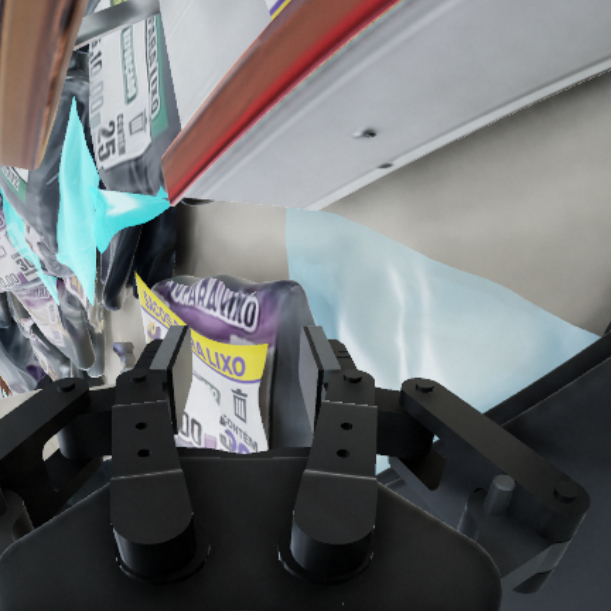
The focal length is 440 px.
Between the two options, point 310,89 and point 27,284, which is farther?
point 27,284

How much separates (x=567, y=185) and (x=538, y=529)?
0.299 ft

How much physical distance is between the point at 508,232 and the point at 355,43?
0.08 meters

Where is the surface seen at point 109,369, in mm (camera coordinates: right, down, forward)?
(-293, 96, 616)

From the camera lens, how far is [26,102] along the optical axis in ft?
0.29

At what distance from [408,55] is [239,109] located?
4.4 centimetres

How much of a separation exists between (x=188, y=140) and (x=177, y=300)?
129mm

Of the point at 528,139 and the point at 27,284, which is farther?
the point at 27,284

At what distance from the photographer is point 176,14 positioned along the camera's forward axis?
14.5cm

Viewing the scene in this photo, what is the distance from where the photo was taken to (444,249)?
0.15 meters

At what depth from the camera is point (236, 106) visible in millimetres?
105

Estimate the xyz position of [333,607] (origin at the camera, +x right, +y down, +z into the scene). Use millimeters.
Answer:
(5, 41, 51)

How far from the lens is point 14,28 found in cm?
6.4

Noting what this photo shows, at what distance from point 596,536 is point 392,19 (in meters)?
0.13

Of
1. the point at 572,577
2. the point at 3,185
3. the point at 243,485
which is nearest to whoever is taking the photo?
the point at 243,485

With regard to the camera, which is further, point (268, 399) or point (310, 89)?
point (268, 399)

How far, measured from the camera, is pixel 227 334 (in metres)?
0.21

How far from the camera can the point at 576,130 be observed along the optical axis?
0.10 m

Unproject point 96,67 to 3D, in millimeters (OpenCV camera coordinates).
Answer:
(-140, -167, 253)

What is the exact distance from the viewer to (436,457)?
0.11 metres

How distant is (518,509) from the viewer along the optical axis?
0.245 feet

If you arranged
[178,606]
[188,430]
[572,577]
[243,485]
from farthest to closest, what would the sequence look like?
[188,430] → [572,577] → [243,485] → [178,606]

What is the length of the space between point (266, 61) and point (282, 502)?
9.3 centimetres
